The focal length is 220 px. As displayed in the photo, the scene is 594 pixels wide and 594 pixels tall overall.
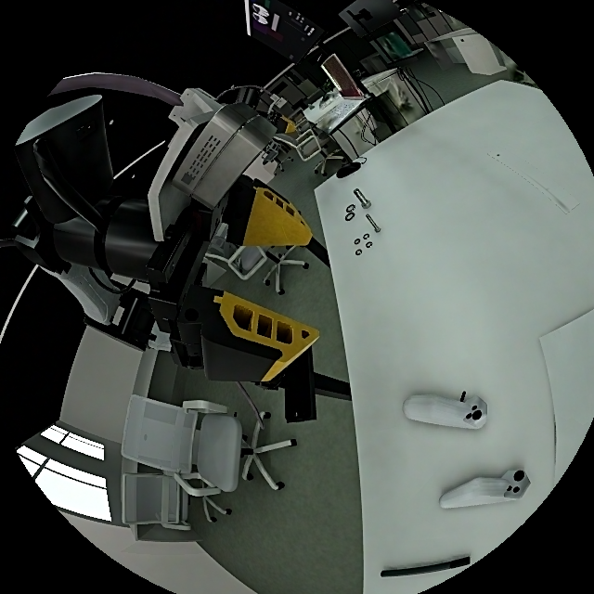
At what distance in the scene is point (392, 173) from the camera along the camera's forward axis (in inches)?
24.07

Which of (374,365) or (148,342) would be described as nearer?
(148,342)

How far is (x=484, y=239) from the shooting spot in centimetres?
31.9

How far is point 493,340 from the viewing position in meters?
0.251

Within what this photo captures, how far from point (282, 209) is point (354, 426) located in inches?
47.90

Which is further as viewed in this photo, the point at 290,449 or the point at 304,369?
the point at 290,449

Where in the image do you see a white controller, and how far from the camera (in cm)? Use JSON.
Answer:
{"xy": [442, 407], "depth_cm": 23.9}

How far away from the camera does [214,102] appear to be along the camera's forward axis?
0.255 feet

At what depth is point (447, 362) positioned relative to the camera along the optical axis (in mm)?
296

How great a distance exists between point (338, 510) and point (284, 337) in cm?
135.6

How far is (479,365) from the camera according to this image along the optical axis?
25.4 centimetres

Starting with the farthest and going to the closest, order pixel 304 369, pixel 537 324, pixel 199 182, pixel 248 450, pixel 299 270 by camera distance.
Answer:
pixel 299 270 > pixel 248 450 > pixel 304 369 > pixel 537 324 > pixel 199 182

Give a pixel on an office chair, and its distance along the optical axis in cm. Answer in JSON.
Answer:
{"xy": [162, 446], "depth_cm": 99.9}

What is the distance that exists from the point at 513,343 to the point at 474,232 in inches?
9.53

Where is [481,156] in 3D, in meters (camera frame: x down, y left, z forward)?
(-0.392, -0.513, 0.371)

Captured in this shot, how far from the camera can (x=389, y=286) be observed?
0.452m

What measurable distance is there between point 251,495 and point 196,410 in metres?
0.822

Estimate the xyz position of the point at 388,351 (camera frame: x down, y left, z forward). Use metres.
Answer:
(0.103, -0.174, 0.388)

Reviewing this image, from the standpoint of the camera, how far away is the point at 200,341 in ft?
0.306
